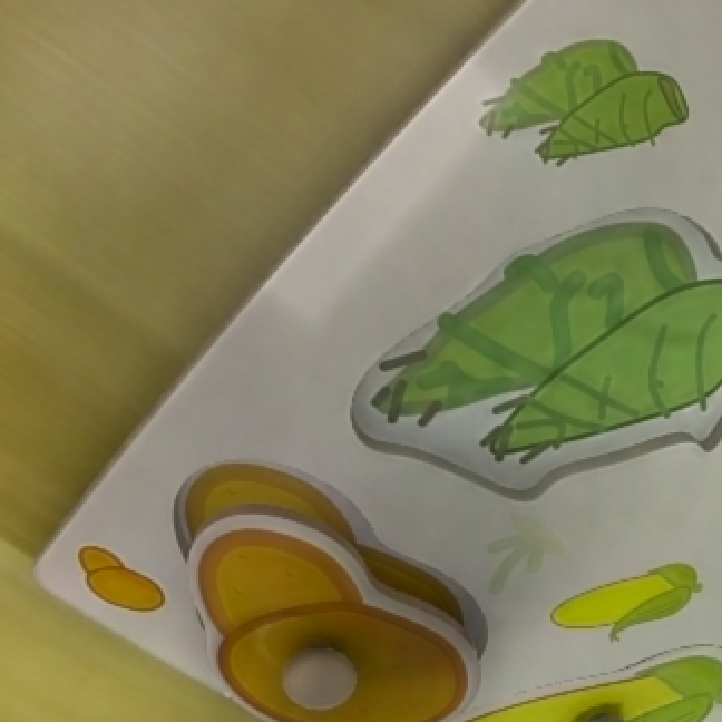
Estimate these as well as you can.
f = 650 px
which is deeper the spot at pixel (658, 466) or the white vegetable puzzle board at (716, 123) I'd go with the spot at pixel (658, 466).
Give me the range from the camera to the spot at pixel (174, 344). About 10.1 cm from the camera.
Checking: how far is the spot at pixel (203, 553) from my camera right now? It's about 10.8 cm away.
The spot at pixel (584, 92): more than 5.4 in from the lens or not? No.
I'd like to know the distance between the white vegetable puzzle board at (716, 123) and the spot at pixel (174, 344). I'd say 9.0 cm.
